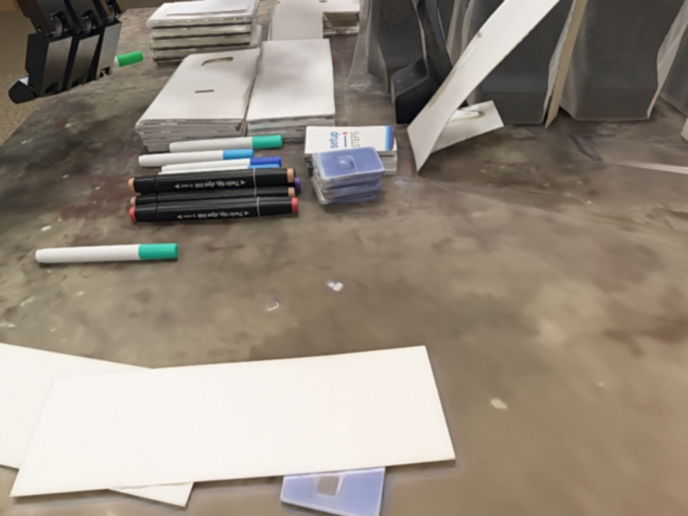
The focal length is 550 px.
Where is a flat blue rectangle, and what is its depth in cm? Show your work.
Location: (340, 493)
Edges: (283, 483), (381, 495)
Size in pixels = √((381 − 283)² + (495 − 483)²) = 99 px
Real size ≈ 5.4 cm
Distance = focal length × real size / size in pixels = 550 × 5.4 / 99 = 30.0 cm
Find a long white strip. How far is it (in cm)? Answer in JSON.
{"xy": [490, 46], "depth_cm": 48.5}
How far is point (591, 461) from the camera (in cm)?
30.2
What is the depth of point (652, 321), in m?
0.37
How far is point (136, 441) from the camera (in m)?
0.33
